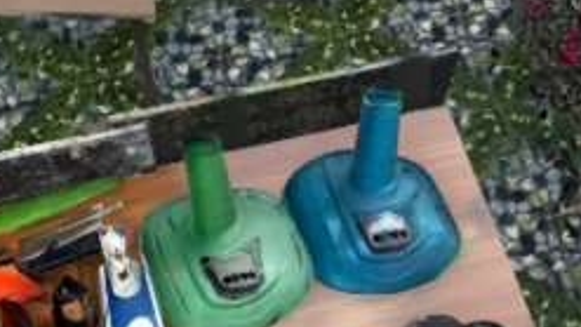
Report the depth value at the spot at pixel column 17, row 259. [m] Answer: About 1.82 m.
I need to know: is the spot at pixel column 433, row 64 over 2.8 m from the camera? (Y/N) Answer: N.
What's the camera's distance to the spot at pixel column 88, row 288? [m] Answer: About 1.84 m.
